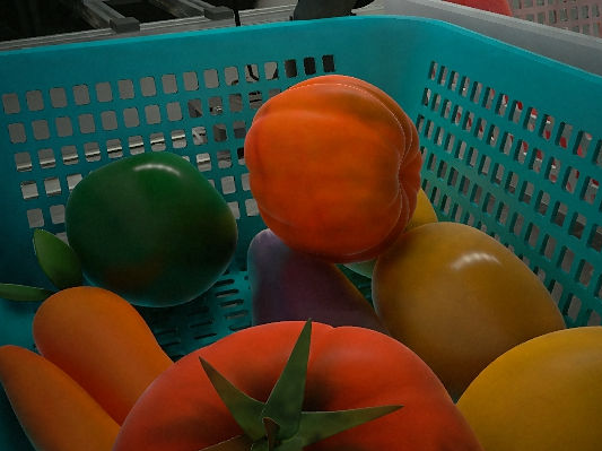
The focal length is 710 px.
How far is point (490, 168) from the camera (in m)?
0.300
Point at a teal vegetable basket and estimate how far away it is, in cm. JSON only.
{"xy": [352, 41], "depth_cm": 37.2}
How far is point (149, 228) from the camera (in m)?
0.283
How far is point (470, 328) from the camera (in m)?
0.228
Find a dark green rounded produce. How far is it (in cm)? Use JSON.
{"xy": [144, 218], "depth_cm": 28.3}
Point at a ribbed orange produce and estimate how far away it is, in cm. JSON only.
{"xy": [321, 162], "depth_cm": 24.4}
